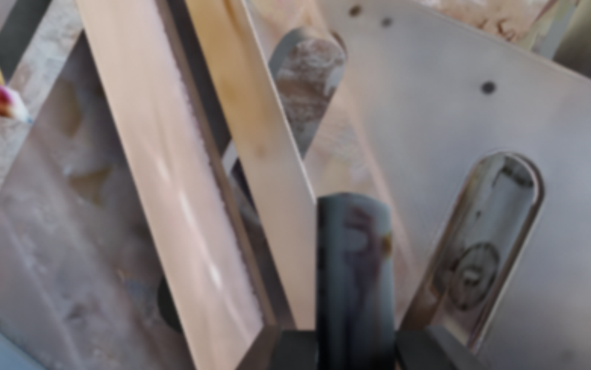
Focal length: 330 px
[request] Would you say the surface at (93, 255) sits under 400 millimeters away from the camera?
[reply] yep
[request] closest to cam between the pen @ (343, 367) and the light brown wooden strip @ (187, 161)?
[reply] the pen
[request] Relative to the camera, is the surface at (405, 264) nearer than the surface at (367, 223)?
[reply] nope
